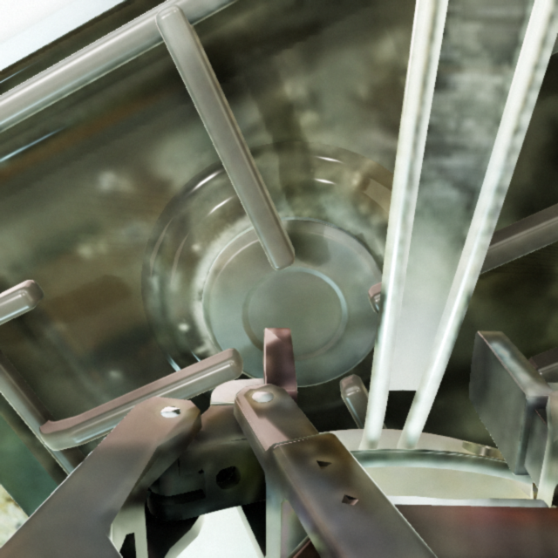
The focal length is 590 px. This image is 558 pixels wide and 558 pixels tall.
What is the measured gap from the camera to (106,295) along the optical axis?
264mm

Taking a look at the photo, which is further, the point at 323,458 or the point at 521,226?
the point at 521,226

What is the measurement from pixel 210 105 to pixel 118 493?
0.428ft

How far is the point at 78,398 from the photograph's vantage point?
11.00 inches

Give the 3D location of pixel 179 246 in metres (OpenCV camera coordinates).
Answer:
(-0.042, -0.014, 0.248)

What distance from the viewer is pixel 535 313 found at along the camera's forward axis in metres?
0.267

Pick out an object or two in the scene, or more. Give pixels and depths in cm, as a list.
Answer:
- stove grate (160, 27): 17.9 cm

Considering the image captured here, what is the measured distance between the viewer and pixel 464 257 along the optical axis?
0.441ft

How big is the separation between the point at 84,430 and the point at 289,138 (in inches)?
5.66

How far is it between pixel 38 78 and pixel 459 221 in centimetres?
13.9

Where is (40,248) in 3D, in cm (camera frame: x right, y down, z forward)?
(-10.3, -1.3, 25.5)

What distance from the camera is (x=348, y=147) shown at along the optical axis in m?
0.238

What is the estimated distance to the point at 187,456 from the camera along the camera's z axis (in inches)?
4.38

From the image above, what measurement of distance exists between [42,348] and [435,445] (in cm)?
17.8

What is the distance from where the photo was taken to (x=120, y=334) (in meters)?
0.272

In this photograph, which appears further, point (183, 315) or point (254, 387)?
point (183, 315)

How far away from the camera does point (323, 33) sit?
0.724ft

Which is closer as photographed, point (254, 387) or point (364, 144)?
point (254, 387)
